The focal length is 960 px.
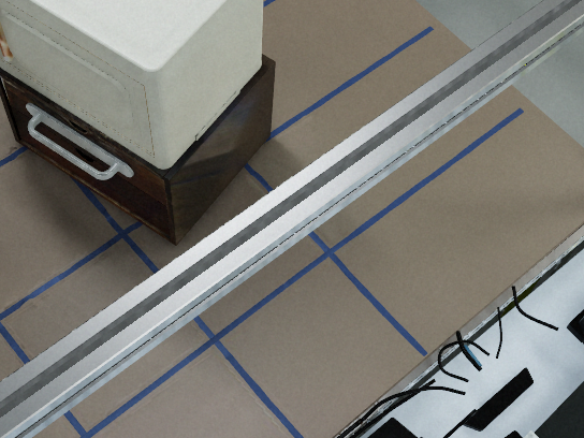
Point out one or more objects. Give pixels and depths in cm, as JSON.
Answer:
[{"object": "dark brown drawer box", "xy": [103, 164], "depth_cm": 151.5}]

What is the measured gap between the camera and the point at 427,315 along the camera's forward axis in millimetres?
1545

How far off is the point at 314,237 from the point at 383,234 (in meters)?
0.118

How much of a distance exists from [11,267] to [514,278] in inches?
32.29

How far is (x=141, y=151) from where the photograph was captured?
4.594 ft

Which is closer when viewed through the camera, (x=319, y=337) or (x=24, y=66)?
(x=24, y=66)

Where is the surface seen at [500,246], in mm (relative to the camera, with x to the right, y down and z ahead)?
(352, 46, 1611)

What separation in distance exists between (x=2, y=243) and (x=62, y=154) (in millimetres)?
211

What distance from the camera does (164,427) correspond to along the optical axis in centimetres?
143.6

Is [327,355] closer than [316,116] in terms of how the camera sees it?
Yes

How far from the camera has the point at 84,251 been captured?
5.145 feet

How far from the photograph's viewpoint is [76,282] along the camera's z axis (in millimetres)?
1541

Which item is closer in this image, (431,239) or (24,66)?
(24,66)

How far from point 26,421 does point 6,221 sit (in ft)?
3.555

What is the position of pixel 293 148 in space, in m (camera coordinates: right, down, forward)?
(0.003, -0.123, 1.683)

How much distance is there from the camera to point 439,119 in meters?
0.672

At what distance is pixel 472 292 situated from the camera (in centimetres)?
156.8

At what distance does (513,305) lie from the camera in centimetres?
226.0
